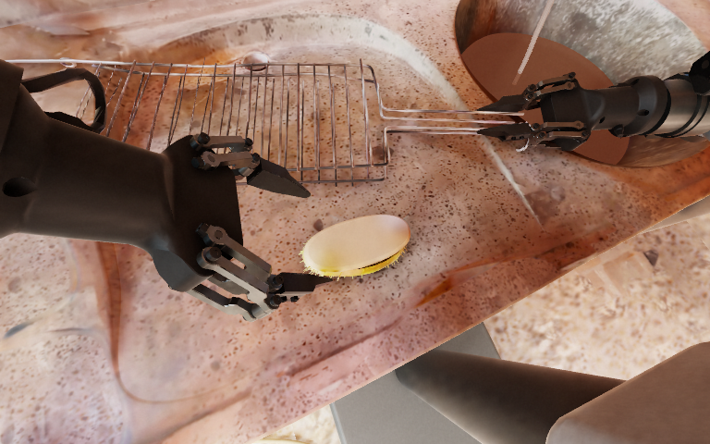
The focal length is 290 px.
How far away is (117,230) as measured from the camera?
0.132 meters

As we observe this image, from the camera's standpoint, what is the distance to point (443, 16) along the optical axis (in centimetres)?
47.1

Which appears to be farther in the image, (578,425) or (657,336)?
(657,336)

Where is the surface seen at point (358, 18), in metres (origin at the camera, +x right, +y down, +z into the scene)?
(0.005, -0.315, 0.454)

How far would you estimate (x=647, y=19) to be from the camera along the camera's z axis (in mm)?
548

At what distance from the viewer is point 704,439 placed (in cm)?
15.4

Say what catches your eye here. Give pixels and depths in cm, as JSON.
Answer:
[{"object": "wire grill rack", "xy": [350, 166], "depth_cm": 32.6}, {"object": "yellow scrubbing brush", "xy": [358, 238], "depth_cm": 30.3}]

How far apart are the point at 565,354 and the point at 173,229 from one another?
1.545m

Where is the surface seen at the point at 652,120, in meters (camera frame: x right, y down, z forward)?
(0.346, -0.118, 0.343)

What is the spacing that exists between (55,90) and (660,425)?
648mm

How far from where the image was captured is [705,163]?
41.2 centimetres

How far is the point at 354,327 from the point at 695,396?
245 millimetres

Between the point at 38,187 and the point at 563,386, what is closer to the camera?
the point at 38,187

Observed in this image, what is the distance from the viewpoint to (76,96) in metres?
0.362

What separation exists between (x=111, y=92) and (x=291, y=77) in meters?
0.241

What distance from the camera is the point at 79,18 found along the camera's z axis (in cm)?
39.1

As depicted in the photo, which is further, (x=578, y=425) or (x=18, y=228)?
(x=578, y=425)

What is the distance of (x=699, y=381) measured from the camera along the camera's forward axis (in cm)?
20.1
